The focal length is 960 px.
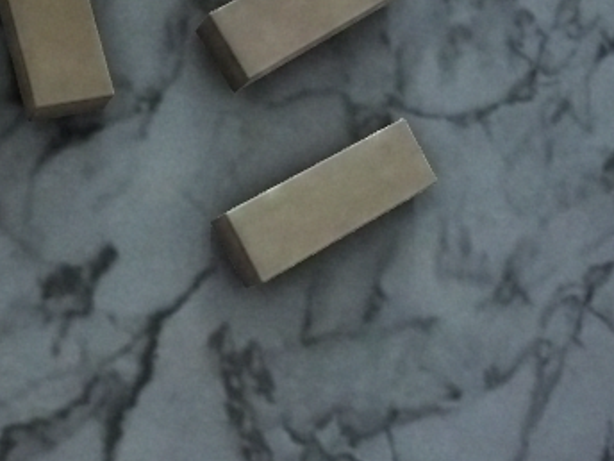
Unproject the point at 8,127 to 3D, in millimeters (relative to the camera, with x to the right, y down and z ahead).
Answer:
(-92, -31, 287)

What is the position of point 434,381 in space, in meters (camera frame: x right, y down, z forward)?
(0.043, 0.052, 0.335)

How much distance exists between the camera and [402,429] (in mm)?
326

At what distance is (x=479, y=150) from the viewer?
35.9cm

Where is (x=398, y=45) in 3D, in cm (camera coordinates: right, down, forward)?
(3.3, -6.7, 35.3)

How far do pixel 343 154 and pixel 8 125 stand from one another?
0.354 feet

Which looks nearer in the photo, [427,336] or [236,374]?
[236,374]

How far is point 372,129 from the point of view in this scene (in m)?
0.342

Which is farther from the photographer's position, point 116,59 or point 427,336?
point 427,336

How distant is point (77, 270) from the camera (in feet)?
0.946

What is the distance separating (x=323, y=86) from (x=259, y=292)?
0.077 meters

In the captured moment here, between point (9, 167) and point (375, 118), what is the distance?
13.0 cm

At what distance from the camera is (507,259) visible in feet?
1.169

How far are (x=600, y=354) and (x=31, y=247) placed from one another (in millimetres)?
213

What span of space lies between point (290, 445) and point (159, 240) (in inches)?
3.07

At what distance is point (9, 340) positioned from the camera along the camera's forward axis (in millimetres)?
276

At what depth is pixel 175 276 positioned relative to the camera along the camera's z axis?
302 millimetres

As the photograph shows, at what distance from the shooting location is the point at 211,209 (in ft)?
1.019

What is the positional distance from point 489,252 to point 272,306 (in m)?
0.088

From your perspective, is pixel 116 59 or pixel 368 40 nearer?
pixel 116 59

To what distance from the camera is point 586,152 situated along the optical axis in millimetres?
380
